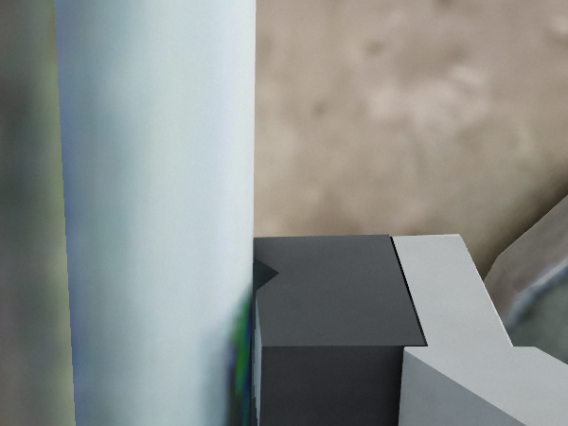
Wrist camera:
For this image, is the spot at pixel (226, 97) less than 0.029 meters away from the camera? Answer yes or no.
No

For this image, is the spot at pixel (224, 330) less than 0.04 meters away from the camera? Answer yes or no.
No

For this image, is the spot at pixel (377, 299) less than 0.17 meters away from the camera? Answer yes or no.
Yes

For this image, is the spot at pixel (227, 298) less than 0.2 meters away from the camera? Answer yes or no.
Yes

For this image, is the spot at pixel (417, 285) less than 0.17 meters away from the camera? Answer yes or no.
Yes

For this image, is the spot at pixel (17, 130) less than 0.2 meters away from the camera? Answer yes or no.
Yes

